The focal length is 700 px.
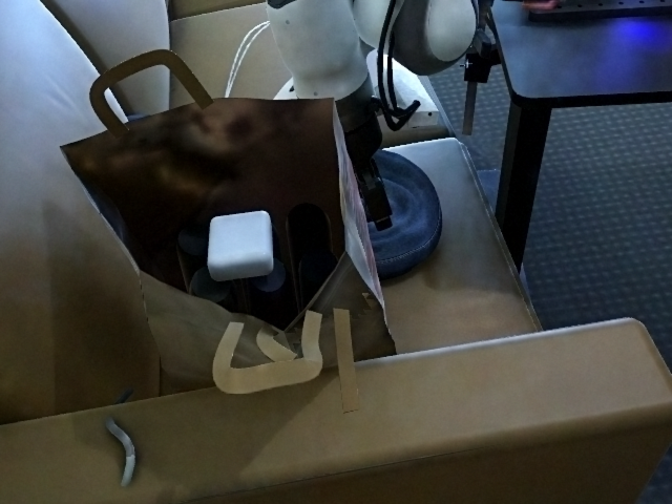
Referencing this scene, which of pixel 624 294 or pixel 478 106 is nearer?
pixel 624 294

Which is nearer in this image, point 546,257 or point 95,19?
point 95,19

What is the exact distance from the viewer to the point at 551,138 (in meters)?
1.85

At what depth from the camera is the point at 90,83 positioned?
0.93 metres

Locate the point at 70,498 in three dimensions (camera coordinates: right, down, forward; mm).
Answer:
(-209, 194, 547)

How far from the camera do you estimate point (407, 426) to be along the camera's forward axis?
0.57 m

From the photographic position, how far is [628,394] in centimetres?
57.6

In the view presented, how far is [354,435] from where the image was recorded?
56.9 cm

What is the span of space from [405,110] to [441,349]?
0.26 m

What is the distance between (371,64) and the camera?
1.36 m

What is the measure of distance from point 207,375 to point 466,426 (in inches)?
9.62

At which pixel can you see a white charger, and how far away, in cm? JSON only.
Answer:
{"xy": [253, 250], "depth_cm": 64.4}

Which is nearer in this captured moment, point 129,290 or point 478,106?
point 129,290

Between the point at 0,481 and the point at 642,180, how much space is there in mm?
1587

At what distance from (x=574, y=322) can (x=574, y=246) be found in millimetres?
219

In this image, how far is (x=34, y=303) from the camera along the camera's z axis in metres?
0.64

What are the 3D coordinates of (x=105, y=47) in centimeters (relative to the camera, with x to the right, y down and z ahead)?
(-34.5, -30.6, 104.1)

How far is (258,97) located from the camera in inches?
51.47
